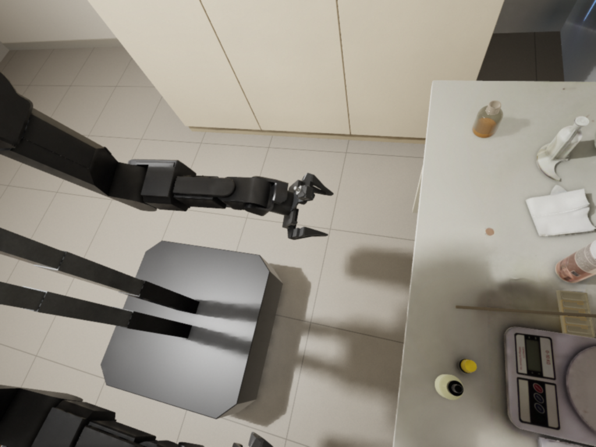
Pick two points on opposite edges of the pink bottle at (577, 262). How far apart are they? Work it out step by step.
Physical size ≈ 5.0 cm
Edge pixels: (572, 253), (586, 278)
Size in the image = √((586 − 572)² + (278 − 253)²) = 29 px
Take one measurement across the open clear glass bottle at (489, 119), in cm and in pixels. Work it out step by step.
Physical size ≈ 5.4 cm
Edge pixels: (477, 113), (499, 124)
Size in the image = √((499 − 477)² + (124 − 113)²) = 25 px
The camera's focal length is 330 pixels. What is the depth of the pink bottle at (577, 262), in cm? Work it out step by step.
Distance = focal length × physical size ÷ size in the image = 330 × 5.0 ÷ 29 = 56.9 cm
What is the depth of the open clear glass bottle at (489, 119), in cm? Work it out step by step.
Distance = focal length × physical size ÷ size in the image = 330 × 5.4 ÷ 25 = 71.3 cm
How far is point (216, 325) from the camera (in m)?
1.27
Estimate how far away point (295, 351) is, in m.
1.40
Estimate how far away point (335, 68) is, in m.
1.35
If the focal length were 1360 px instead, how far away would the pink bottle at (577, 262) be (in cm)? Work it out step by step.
Distance = focal length × physical size ÷ size in the image = 1360 × 5.0 ÷ 29 = 234.5 cm
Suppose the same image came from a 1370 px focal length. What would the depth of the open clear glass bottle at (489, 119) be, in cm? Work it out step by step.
Distance = focal length × physical size ÷ size in the image = 1370 × 5.4 ÷ 25 = 295.9 cm
